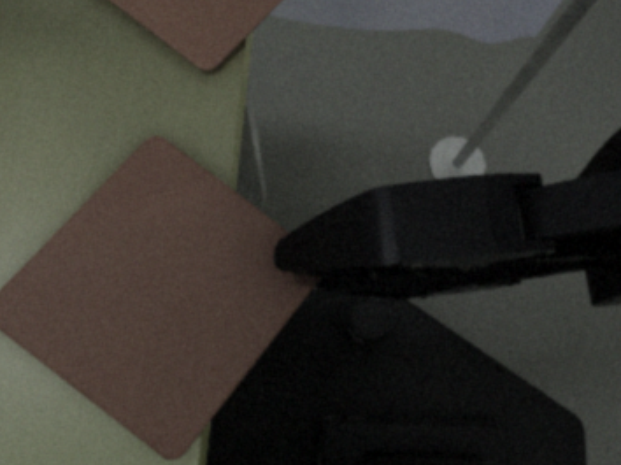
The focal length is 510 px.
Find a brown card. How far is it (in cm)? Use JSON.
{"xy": [200, 293], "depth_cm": 20.9}
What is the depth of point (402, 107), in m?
1.078
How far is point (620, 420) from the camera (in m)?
0.977
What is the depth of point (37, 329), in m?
0.199
